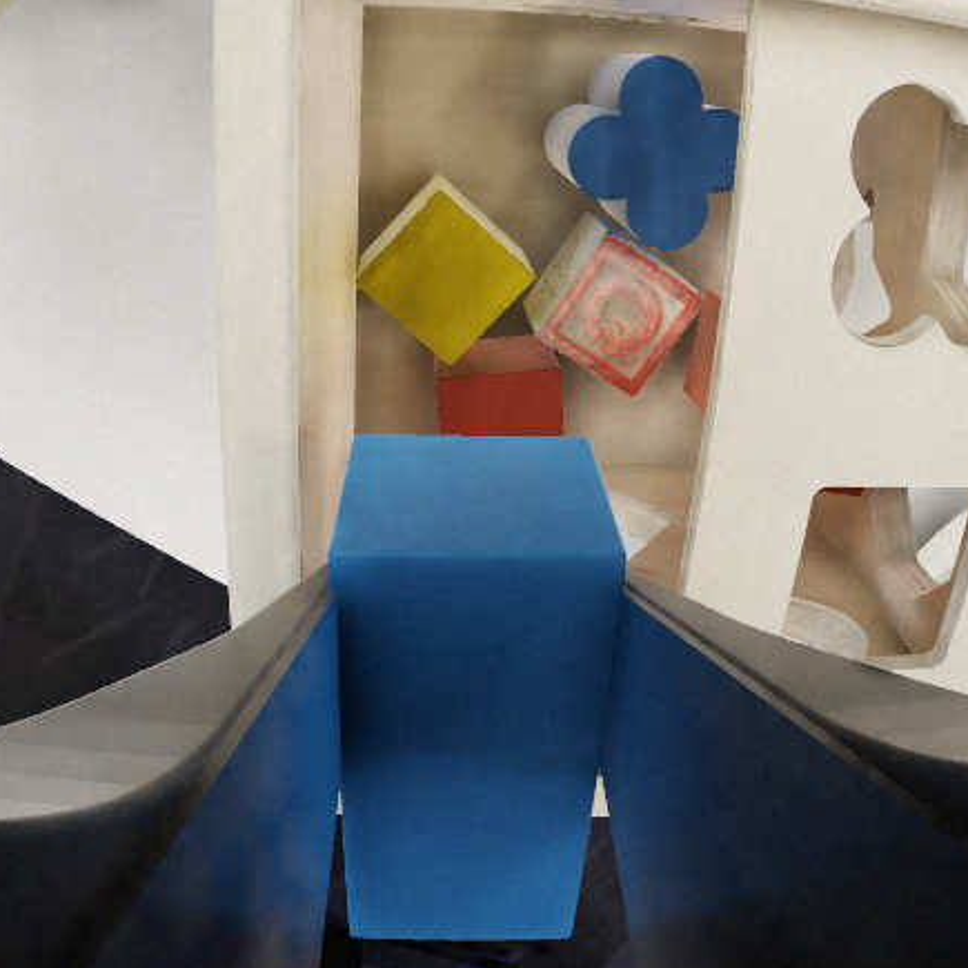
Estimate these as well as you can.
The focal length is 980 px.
> will need to grip the blue block at x=490, y=837, how wide is it
A rough figure will do.
Around 1 inch
> Estimate the camera's range to the blue block at x=490, y=837. A rough figure will do.
Around 4 inches
> Distance between the blue clover block at x=637, y=125 and the blue block at x=490, y=837 please
A rough figure will do.
Around 6 inches
